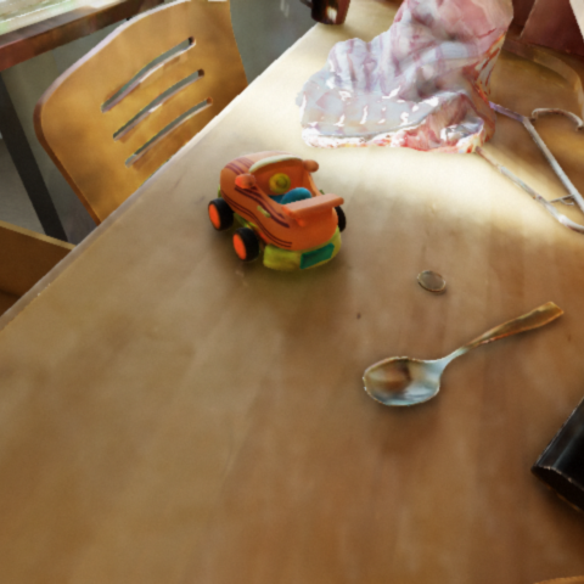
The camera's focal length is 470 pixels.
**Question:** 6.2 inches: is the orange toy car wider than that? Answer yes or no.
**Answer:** No

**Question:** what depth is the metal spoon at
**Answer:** 12.7 inches

